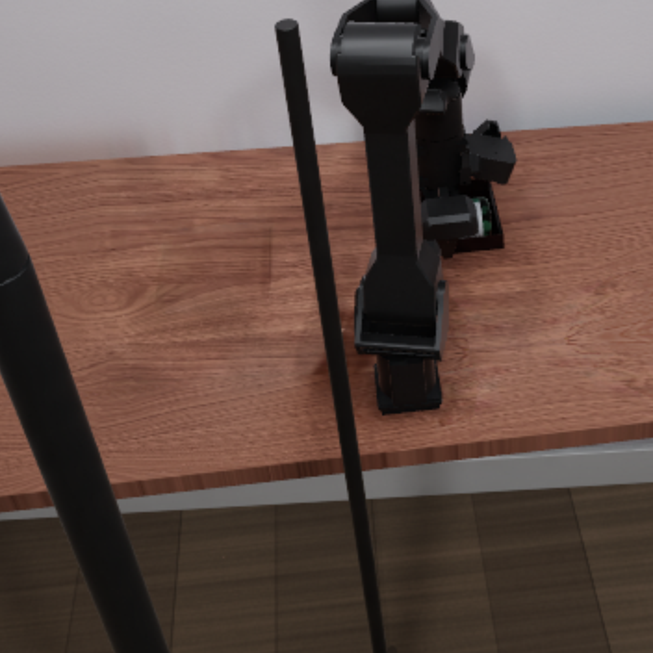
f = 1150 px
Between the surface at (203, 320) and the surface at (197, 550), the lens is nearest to the surface at (203, 320).
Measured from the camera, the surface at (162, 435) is 1.18 metres away.
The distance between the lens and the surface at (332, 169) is 1.48 metres.
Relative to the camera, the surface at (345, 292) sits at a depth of 1.31 metres.
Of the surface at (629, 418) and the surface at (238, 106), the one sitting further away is the surface at (238, 106).
